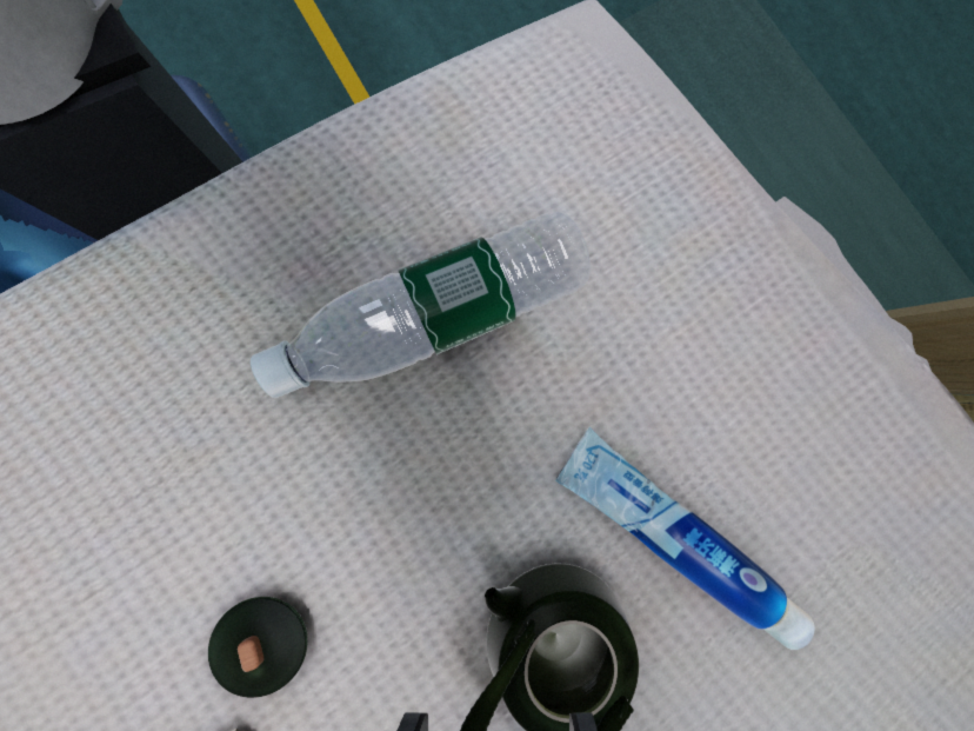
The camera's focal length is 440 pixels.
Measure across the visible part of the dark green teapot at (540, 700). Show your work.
Actual size ≈ 8.8 cm
Endpoints: (484, 690), (629, 718)
Size in the image = sqrt((629 - 484)^2 + (718 - 690)^2) = 148 px
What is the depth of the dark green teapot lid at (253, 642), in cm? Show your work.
Actual size ≈ 6.1 cm
Endpoints: (224, 613), (291, 680)
Size in the image = sqrt((291 - 224)^2 + (680 - 613)^2) = 95 px
Depth = focal length * actual size / size in the image = 440 * 6.1 / 95 = 28.3 cm
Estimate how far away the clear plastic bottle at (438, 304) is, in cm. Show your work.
Actual size ≈ 6.0 cm
Endpoints: (420, 260), (455, 346)
Size in the image = sqrt((455 - 420)^2 + (346 - 260)^2) = 93 px
Depth = focal length * actual size / size in the image = 440 * 6.0 / 93 = 28.4 cm
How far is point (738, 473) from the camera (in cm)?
34.8
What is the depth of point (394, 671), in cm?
30.6
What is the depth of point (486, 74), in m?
0.370
